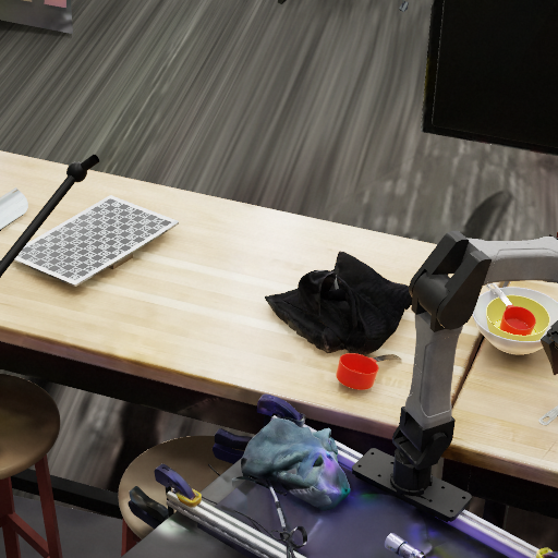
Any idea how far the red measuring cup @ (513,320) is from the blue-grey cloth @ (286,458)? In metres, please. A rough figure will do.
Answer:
0.6 m
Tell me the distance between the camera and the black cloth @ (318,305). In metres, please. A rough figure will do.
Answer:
2.7 m
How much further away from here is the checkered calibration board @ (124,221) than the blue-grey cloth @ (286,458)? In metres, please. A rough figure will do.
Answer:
0.6 m
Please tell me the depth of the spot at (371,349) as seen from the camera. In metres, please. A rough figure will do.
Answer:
2.6 m
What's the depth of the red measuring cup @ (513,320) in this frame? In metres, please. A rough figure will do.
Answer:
2.7 m
